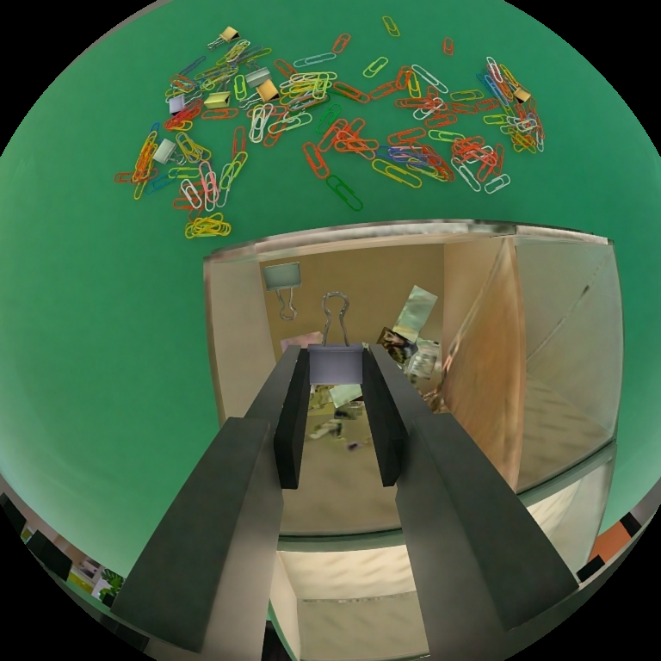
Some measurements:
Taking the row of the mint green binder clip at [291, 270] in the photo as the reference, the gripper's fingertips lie below it.
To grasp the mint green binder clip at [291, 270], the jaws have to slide left.
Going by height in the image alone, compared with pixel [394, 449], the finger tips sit higher.
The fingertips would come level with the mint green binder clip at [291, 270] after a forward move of 1.6 inches.
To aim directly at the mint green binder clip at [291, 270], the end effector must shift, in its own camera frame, up.
